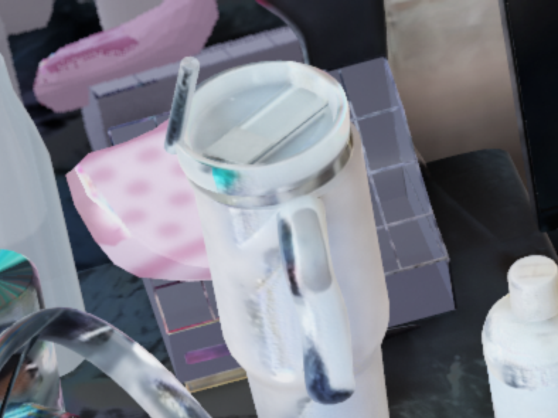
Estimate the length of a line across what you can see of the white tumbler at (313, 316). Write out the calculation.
Actual span ≈ 9.9 cm
Edge pixels: (223, 337), (387, 299)
Span in pixels = √((387 − 223)² + (337 − 299)²) = 168 px
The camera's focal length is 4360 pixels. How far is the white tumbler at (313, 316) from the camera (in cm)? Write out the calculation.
Distance = focal length × actual span ÷ span in pixels = 4360 × 9.9 ÷ 168 = 256.9 cm
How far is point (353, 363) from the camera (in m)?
2.556
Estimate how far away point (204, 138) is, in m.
2.500
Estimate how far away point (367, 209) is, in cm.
251.3
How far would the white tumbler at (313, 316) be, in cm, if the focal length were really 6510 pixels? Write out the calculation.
Distance = focal length × actual span ÷ span in pixels = 6510 × 9.9 ÷ 168 = 383.6 cm
